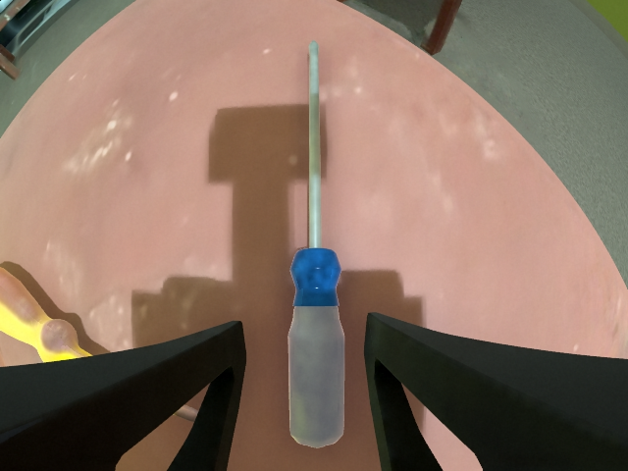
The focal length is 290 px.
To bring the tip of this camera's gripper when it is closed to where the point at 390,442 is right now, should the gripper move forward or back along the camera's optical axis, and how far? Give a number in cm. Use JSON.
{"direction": "back", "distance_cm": 3.0}

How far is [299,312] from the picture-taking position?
0.08m

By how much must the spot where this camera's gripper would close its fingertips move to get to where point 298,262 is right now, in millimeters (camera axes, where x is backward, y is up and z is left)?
(-2, 22, 2)

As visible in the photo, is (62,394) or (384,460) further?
(384,460)

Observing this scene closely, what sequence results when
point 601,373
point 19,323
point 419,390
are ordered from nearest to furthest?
point 601,373 → point 419,390 → point 19,323

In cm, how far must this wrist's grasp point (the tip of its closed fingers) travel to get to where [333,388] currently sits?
1.7

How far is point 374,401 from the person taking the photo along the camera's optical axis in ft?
0.20

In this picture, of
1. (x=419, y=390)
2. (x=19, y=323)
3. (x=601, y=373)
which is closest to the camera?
(x=601, y=373)

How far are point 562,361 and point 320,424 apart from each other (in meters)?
0.07

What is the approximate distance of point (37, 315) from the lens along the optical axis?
76 millimetres

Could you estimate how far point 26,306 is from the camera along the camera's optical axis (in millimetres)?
75

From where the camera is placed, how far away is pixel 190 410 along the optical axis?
77 mm

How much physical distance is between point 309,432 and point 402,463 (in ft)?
0.10

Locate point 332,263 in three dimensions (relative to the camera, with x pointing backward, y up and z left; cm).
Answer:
(-8.1, -0.8, -0.5)

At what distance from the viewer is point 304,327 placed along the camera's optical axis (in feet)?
0.25

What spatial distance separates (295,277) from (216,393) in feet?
0.13

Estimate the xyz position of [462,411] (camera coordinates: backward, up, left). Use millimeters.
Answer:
(-25, -20, -17)

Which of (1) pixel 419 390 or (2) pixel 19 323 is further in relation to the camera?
(2) pixel 19 323

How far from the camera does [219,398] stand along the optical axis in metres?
0.06

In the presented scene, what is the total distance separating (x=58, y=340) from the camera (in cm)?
7.3

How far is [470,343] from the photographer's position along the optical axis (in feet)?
0.12

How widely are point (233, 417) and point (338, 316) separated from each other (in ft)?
0.14

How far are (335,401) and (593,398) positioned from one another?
0.232 ft

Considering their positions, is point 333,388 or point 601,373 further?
point 333,388

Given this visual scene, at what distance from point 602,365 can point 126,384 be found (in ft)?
0.17

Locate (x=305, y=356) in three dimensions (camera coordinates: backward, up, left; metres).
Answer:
(-0.073, -0.033, 0.002)

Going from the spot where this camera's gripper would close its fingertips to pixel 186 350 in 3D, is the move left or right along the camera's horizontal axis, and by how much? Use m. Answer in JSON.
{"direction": "left", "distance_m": 0.019}
